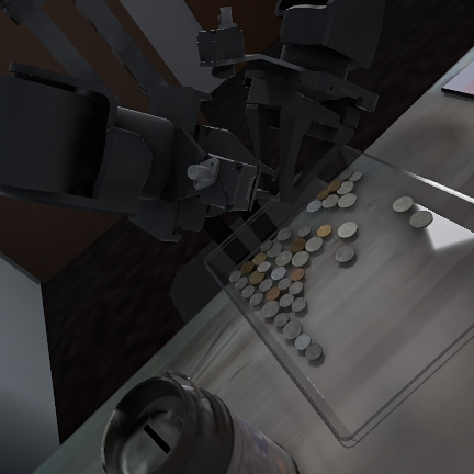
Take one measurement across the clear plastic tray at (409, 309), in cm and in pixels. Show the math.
True size ≈ 25.3 cm
Edge pixels: (275, 357), (460, 193)
Size in pixels = √((460 - 275)² + (357 - 193)²) = 247 px
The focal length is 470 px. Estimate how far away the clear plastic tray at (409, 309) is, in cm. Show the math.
Depth = focal length · true size / size in pixels = 470 · 25.3 / 247 = 48.1 cm
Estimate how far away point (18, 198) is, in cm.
26.8
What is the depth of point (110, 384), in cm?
178.7
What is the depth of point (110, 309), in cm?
211.3
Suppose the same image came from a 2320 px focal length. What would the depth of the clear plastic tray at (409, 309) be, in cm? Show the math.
Depth = focal length · true size / size in pixels = 2320 · 25.3 / 247 = 237.6 cm
